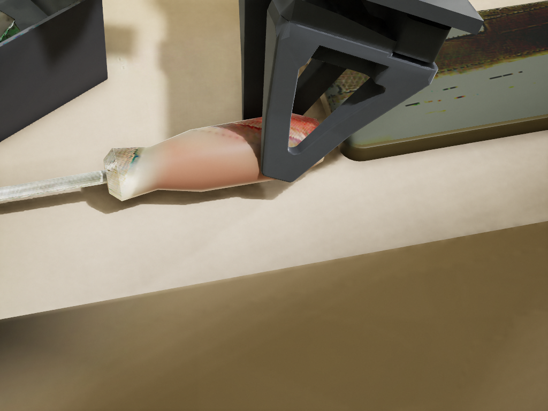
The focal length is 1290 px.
From the viewpoint of this photo, the red screwdriver near (210,167) is 0.52 m away.
Judging by eye, the point at (534,384) is 0.67 m from the camera.
The straight-line distance between the red screwdriver near (210,167) and the point at (480,376) is 0.21 m.
Relative to the camera, the point at (538,322) sits at a depth of 0.62 m.
The point at (116,95) and the point at (51,198) are 0.06 m apart.
